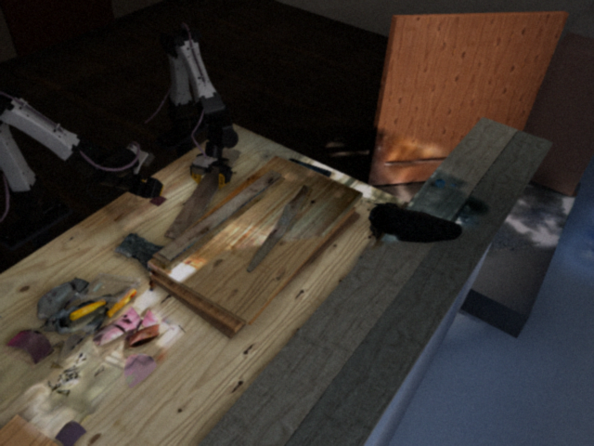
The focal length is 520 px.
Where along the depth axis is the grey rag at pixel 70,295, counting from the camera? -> about 1.36 m
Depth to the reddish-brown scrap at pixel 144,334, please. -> about 1.27 m
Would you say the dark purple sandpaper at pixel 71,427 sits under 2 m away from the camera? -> yes
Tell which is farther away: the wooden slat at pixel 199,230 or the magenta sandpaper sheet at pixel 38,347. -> the wooden slat
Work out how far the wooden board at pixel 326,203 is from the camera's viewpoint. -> about 1.59 m
